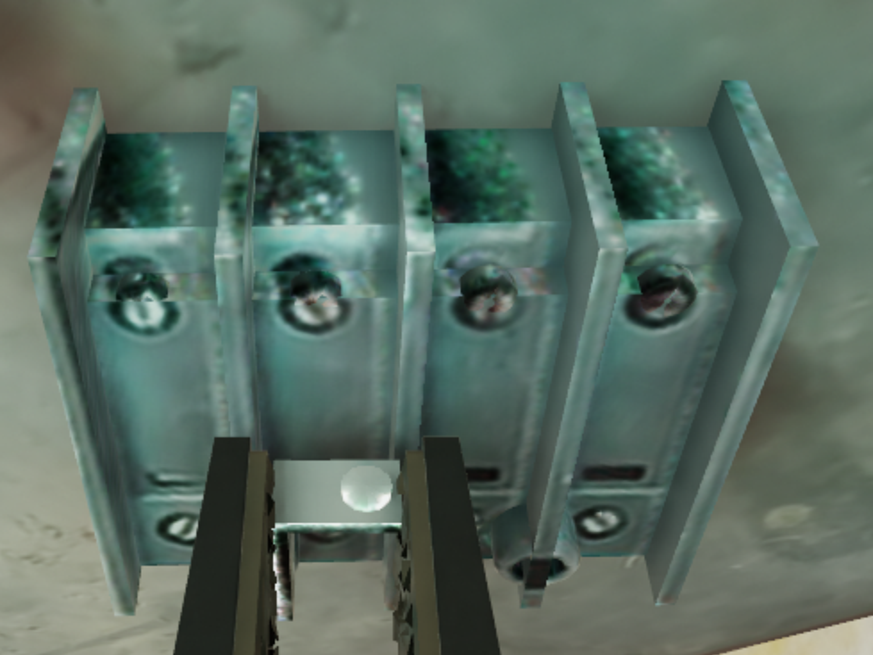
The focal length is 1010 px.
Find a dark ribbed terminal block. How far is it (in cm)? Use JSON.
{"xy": [397, 284], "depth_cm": 12.2}
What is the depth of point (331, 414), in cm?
13.4
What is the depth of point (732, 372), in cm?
12.2
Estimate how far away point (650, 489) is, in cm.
14.6
